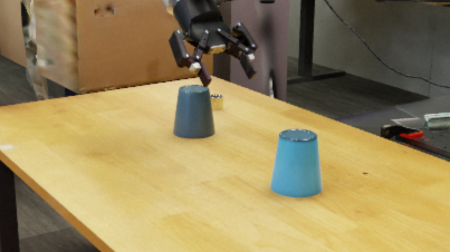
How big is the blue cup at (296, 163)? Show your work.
True size ≈ 10.3 cm
Opposite edges: (296, 128), (296, 197)
Size in the image = 197 − 128 = 69 px
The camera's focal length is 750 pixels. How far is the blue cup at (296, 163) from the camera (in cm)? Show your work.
Distance from the camera = focal length × true size / size in the image = 750 × 10.3 / 69 = 112.0 cm
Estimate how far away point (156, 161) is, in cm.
122.3
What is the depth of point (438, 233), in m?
0.963
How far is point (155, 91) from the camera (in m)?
1.648
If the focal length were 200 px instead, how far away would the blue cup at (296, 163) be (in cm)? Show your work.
Distance from the camera = focal length × true size / size in the image = 200 × 10.3 / 69 = 29.9 cm
